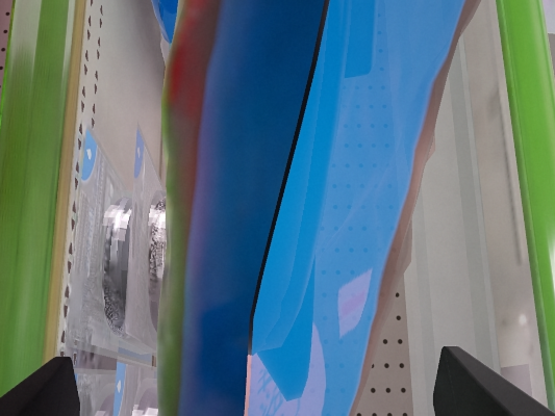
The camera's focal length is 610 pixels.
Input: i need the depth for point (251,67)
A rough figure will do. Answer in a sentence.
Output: Relative to the camera, point (251,67) sits at a depth of 6 cm.
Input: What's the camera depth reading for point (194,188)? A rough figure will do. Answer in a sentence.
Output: The estimated depth of point (194,188) from the camera is 8 cm.
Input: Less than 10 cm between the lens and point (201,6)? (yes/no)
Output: yes
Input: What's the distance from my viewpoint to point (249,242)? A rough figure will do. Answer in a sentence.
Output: Point (249,242) is at a depth of 7 cm.
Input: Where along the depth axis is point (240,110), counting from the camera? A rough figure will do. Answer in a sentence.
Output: Point (240,110) appears at a camera distance of 7 cm.
